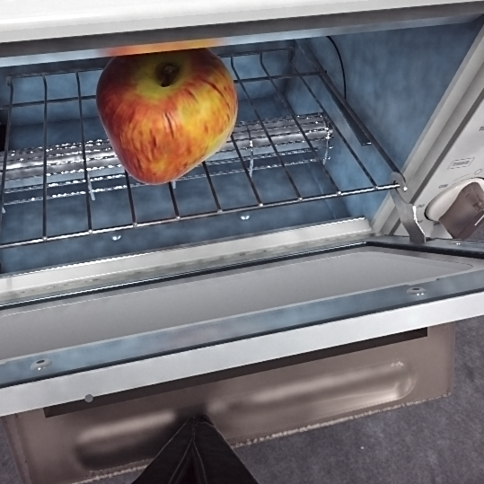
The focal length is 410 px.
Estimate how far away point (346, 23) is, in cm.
16.2
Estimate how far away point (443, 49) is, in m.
0.204
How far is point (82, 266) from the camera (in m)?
0.267
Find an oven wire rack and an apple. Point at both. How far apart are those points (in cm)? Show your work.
Oven wire rack: at (375, 188), depth ≈ 23.3 cm
Apple: at (183, 112), depth ≈ 18.7 cm
Gap across the image ≈ 10.9 cm
Depth gap = 23.3 − 18.7 = 4.6 cm
Total distance = √(gap across the image² + depth gap²) = √(10.9² + 4.6²) = 11.8 cm
